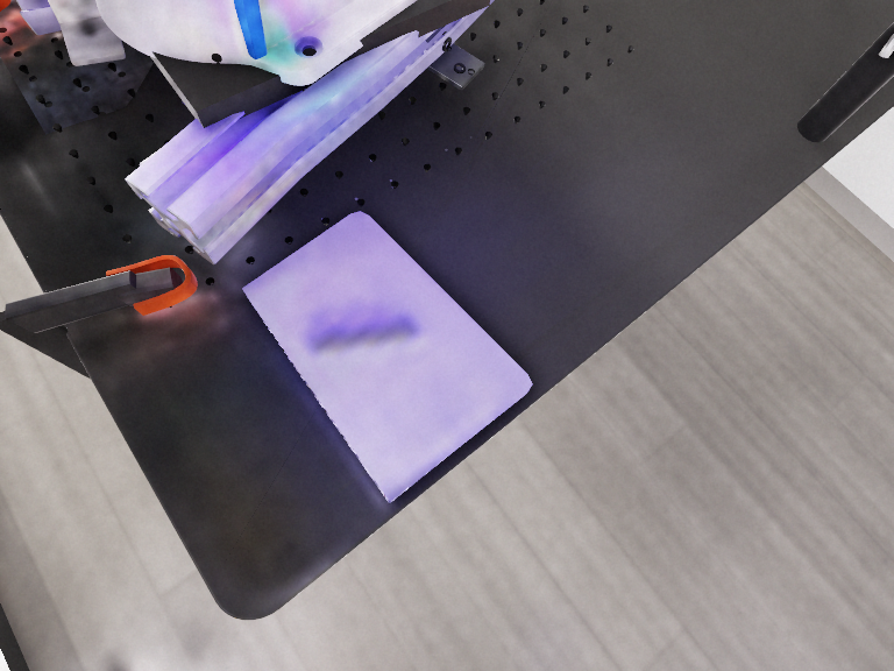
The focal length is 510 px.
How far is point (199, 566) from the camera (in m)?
0.25
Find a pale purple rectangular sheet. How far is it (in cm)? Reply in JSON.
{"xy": [352, 331], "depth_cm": 29.6}
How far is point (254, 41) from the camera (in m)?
0.27
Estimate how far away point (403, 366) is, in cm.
29.2
